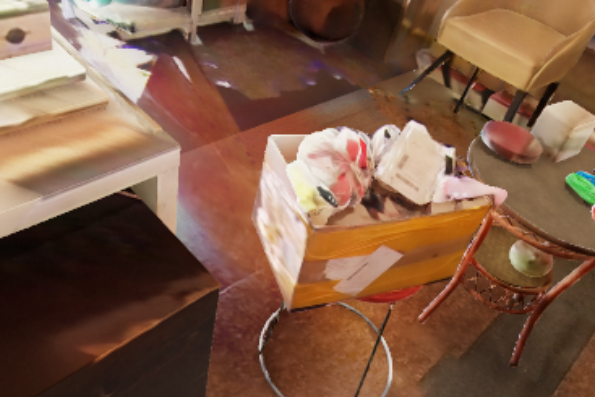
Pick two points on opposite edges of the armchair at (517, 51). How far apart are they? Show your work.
Physical size ≈ 53.9 cm
Edge pixels: (447, 11), (562, 77)
Apparent size = sqrt((562 - 447)^2 + (77 - 11)^2) = 133 px
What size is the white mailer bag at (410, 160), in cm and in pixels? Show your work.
Physical size ≈ 11.3 cm
Edge pixels: (392, 147), (439, 182)
Apparent size = sqrt((439 - 392)^2 + (182 - 147)^2) = 59 px
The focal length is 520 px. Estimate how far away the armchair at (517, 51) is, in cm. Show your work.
Distance = focal length * physical size / apparent size = 520 * 53.9 / 133 = 210.7 cm
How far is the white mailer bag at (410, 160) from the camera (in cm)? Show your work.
Distance = focal length * physical size / apparent size = 520 * 11.3 / 59 = 99.6 cm
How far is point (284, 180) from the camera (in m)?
0.937
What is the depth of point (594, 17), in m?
2.043
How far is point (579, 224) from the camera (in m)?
1.218
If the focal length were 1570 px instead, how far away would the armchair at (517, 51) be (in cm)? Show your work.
Distance = focal length * physical size / apparent size = 1570 * 53.9 / 133 = 636.3 cm
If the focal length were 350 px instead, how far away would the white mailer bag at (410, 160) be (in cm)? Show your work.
Distance = focal length * physical size / apparent size = 350 * 11.3 / 59 = 67.0 cm
